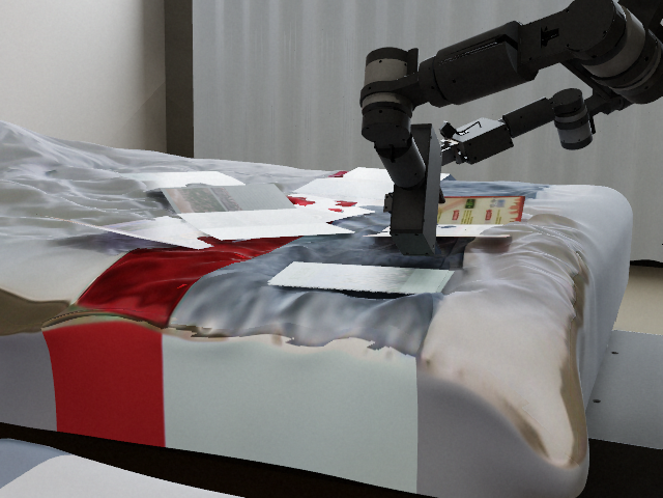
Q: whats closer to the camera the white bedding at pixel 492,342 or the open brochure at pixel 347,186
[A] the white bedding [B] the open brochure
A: A
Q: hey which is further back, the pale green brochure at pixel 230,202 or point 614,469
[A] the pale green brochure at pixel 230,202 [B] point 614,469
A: A
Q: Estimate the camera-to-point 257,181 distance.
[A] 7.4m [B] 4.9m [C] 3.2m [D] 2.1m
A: D
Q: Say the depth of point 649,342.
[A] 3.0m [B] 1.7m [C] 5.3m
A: B
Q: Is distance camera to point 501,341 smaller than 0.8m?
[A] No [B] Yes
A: A
